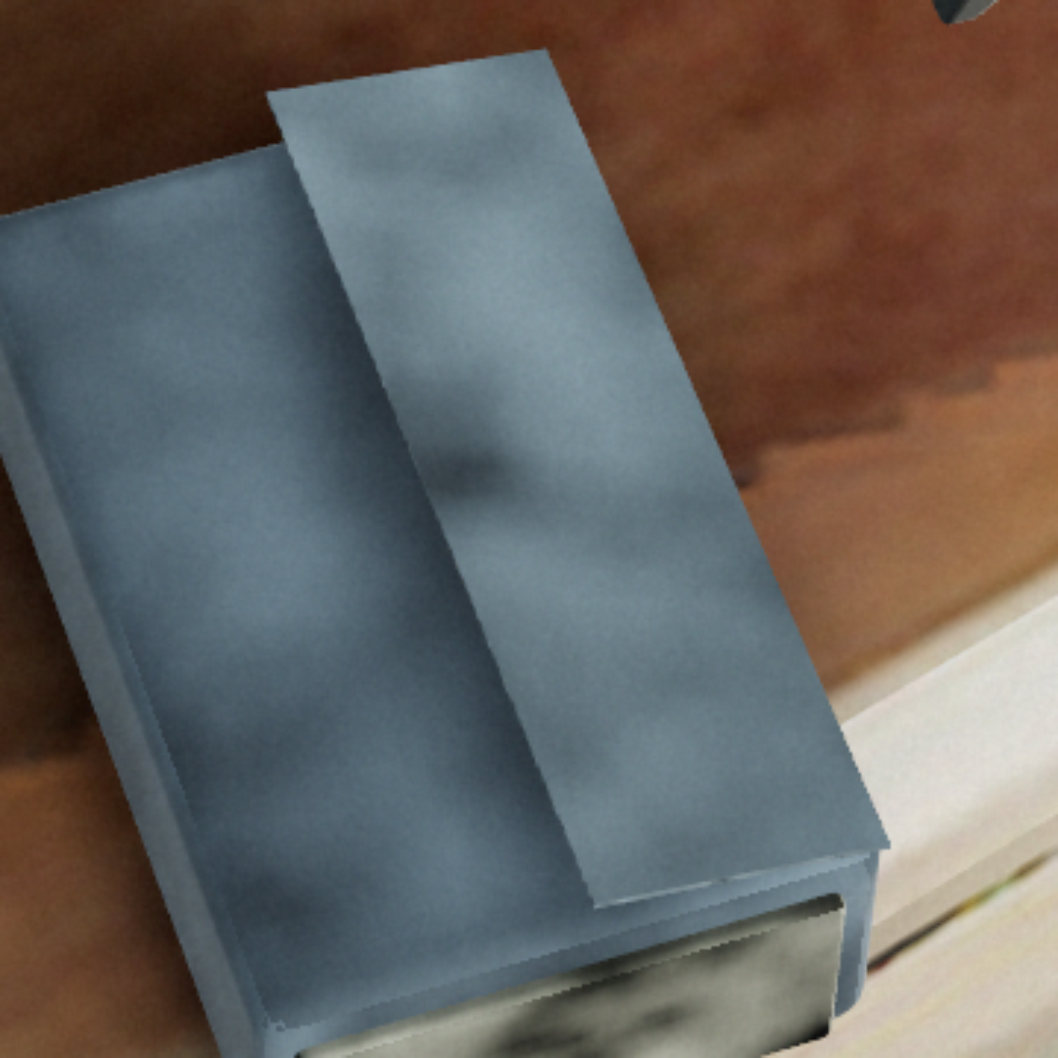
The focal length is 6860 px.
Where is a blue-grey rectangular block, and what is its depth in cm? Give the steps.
Location: (539, 803)
Edge pixels: (100, 728), (740, 494)
Size in pixels = sqrt((740 - 100)**2 + (728 - 494)**2) = 681 px
Actual size ~ 5.5 cm
Distance from the camera = focal length * actual size / size in pixels = 6860 * 5.5 / 681 = 55.4 cm
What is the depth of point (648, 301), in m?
0.563
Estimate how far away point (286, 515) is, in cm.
55.0
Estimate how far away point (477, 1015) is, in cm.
52.9
